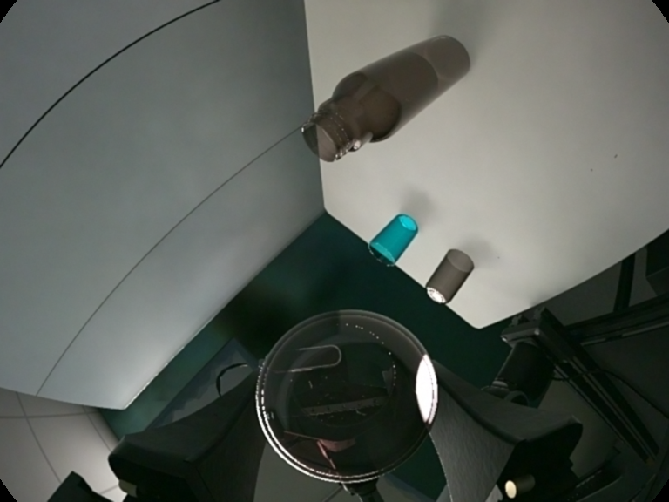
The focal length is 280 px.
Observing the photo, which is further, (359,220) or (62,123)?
(359,220)

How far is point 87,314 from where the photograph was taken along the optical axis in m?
0.493

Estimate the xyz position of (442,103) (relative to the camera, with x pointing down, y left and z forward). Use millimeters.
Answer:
(-201, -146, 324)

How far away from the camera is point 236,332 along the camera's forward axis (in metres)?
1.738

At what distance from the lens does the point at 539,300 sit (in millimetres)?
437

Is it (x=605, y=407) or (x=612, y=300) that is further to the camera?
(x=612, y=300)

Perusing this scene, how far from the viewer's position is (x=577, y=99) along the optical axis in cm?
18.1

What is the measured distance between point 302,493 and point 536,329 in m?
1.839

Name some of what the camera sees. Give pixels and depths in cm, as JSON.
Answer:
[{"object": "grey clear cup", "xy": [455, 274], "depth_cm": 51.1}, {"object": "teal clear cup", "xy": [395, 246], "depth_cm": 54.7}, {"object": "pink clear cup", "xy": [311, 395], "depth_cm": 7.6}, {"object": "brown bottle", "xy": [381, 109], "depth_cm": 18.8}]

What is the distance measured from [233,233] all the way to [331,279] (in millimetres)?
1178

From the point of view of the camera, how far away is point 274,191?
0.810 m

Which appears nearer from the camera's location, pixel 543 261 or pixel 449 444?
pixel 449 444

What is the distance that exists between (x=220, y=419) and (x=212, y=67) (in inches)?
23.07

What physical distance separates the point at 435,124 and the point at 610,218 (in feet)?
0.924

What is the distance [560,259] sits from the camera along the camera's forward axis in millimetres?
340

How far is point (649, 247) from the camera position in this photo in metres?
0.376

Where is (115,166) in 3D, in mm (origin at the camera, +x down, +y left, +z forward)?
(-160, 416, 399)

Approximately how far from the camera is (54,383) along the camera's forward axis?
0.451m
